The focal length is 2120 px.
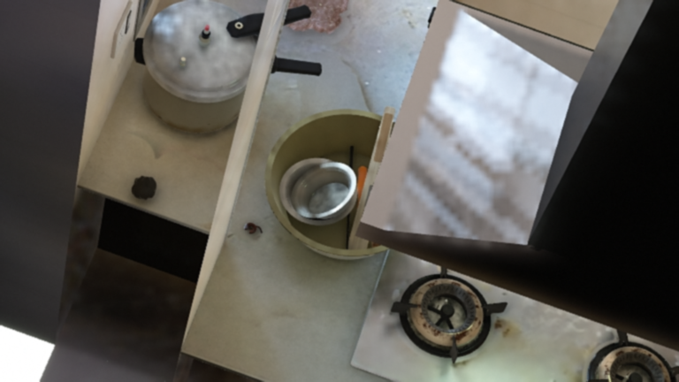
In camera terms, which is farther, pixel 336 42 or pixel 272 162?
pixel 336 42

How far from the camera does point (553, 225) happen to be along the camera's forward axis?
3460 mm

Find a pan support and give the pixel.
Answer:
(486,310)

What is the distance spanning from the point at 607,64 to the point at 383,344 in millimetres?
1204

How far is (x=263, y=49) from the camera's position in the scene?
3497mm

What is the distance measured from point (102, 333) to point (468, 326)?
3.590ft

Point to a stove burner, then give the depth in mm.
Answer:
(421,311), 4311 mm

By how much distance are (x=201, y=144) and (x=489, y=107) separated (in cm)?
92.8

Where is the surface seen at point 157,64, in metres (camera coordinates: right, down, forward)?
(-0.373, -0.258, 4.346)

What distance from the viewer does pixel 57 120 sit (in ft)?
13.698

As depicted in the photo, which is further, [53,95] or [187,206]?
[187,206]

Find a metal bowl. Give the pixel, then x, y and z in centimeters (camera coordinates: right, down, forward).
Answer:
(309, 194), at (-6.2, 0.6, 443.2)

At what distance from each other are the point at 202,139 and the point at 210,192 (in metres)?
0.130

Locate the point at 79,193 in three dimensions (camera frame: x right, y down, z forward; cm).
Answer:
(-54.7, 0.5, 445.2)

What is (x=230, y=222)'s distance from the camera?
14.092 feet

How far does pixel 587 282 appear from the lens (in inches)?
140.47

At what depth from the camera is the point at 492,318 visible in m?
4.371

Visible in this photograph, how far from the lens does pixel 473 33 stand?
12.619 feet

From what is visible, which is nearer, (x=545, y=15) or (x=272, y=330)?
(x=272, y=330)

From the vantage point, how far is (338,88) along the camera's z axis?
4.603 meters
